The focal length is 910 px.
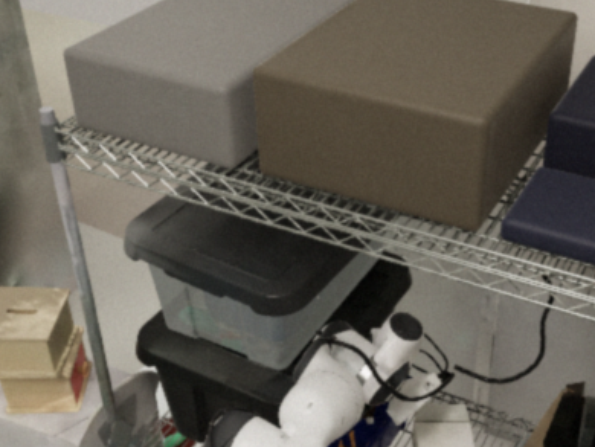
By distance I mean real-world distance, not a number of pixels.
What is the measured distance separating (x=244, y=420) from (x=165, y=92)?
530 mm

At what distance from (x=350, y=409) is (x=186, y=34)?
2.280 feet

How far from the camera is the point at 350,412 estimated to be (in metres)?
1.419

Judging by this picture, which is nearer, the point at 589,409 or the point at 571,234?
the point at 571,234

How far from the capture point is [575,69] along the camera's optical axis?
7.346ft

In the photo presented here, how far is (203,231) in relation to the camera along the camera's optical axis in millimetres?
1834

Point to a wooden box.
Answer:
(45, 327)

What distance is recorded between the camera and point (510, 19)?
1501 mm

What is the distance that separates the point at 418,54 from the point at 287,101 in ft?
0.719

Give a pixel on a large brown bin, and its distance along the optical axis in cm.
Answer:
(421, 58), 137.5 cm

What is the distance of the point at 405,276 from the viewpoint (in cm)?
213.2

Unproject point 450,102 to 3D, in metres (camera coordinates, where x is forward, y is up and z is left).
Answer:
(1.248, 0.168, -0.214)

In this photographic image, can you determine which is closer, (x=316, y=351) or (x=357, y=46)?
(x=357, y=46)

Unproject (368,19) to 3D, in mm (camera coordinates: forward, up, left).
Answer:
(1516, 344, -120)

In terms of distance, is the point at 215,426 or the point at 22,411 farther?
the point at 22,411

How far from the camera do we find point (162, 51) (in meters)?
1.526

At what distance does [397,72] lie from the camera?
1.337 m

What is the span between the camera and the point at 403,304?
2.948m

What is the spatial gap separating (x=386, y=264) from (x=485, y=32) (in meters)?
0.830
